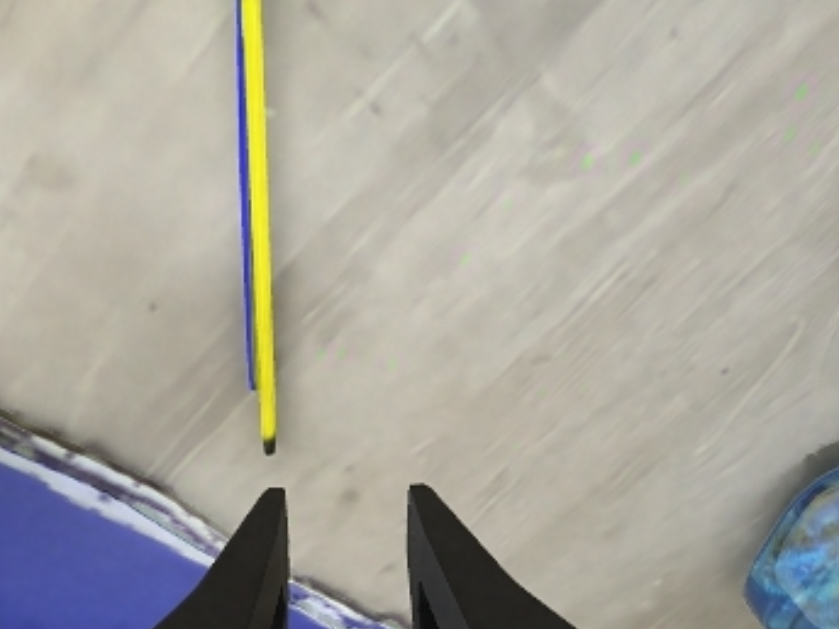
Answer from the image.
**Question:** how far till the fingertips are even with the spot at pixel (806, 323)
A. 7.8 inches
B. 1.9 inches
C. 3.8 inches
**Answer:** C.

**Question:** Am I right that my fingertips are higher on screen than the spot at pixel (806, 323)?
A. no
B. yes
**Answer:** A.

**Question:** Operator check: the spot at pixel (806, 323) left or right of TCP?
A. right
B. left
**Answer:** A.

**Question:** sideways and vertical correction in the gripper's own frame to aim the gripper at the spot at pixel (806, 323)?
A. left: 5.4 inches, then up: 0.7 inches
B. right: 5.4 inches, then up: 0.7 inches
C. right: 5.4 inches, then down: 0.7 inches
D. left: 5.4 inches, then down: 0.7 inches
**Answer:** C.

